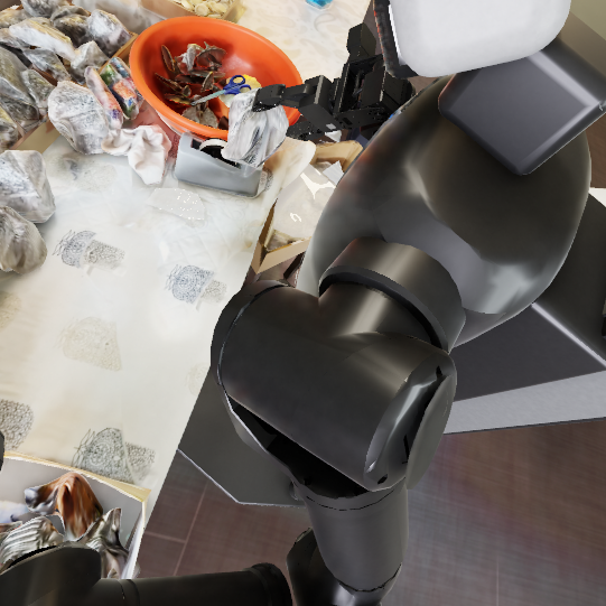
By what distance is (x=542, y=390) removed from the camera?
381 mm

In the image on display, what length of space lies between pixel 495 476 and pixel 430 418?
177.4 centimetres

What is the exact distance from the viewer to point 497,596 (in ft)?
5.10

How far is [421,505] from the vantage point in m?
1.58

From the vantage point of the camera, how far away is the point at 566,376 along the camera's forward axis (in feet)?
1.07

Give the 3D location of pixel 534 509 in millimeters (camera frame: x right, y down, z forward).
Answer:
(998, 838, 1704)

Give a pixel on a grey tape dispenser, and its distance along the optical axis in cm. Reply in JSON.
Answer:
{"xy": [202, 169], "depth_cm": 87.1}

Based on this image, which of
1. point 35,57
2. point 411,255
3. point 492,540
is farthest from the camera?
point 492,540

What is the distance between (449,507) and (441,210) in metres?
1.67

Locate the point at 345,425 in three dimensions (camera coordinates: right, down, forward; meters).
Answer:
(0.024, 0.057, 0.207)

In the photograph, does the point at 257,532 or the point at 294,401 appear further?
the point at 257,532

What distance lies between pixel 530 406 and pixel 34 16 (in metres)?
1.21

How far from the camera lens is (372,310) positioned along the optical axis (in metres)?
0.23

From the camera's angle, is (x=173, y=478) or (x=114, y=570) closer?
(x=114, y=570)

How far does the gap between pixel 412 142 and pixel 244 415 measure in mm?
228

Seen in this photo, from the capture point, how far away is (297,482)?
0.28 meters

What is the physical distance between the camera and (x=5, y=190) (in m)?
0.69

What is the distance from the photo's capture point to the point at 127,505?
2.321ft
